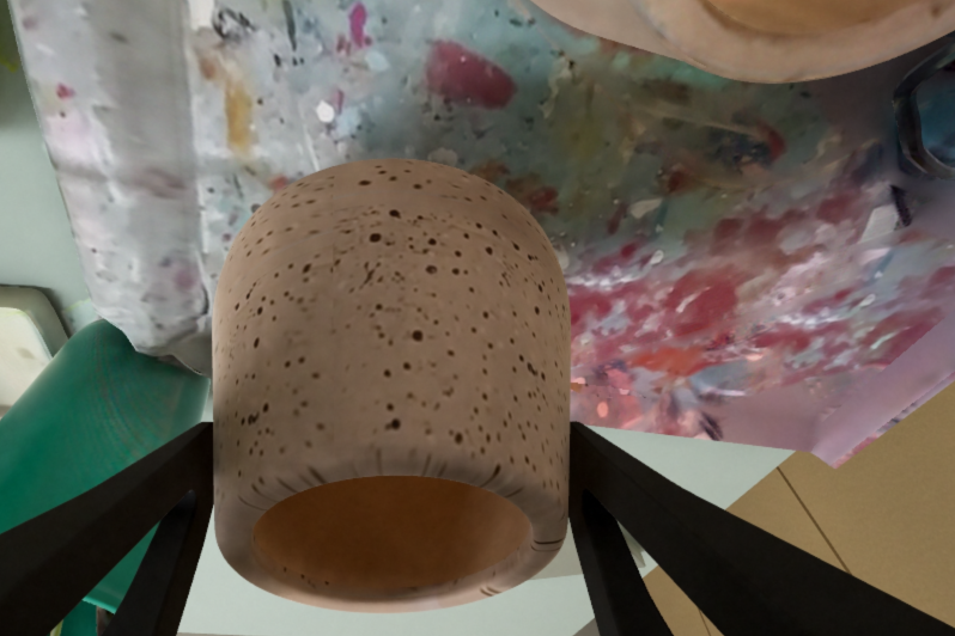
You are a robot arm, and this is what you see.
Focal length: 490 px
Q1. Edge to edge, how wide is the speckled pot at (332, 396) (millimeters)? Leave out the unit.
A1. 73

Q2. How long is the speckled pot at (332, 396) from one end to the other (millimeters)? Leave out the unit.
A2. 104

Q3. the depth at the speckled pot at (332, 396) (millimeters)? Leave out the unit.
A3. 82

